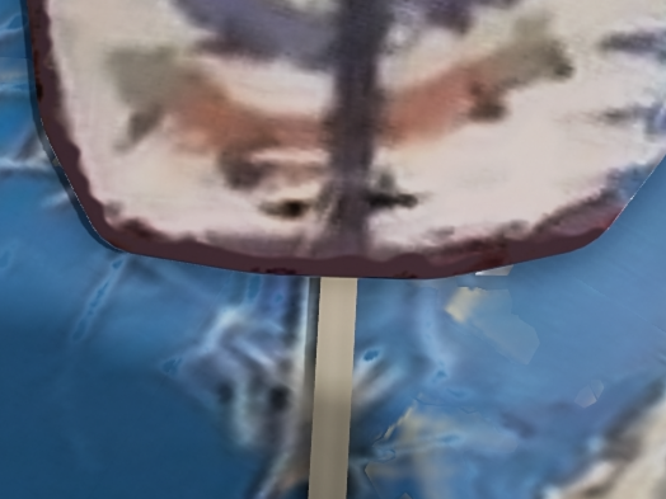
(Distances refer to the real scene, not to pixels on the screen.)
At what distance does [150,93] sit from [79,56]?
0.061 feet

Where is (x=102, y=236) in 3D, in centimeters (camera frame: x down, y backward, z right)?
(-0.3, -12.8, -5.2)

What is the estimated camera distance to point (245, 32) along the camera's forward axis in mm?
133

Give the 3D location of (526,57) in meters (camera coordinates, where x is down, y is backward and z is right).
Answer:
(-0.046, -0.133, 0.046)

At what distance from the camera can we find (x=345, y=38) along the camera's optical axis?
0.133m

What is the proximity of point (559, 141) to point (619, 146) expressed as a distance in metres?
0.014

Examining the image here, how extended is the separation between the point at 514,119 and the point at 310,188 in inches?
2.00

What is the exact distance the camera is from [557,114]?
5.17 inches

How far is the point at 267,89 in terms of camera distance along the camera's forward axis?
0.432 ft

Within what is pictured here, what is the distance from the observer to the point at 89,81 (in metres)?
0.132

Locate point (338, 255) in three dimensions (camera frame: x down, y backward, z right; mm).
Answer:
(1, -127, 1)

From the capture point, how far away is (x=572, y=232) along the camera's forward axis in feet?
0.420

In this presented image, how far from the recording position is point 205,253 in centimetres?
12.7

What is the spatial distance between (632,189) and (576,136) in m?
0.018

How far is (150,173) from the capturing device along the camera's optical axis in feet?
0.424

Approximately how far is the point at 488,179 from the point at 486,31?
36 millimetres

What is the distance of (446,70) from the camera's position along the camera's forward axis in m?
0.133
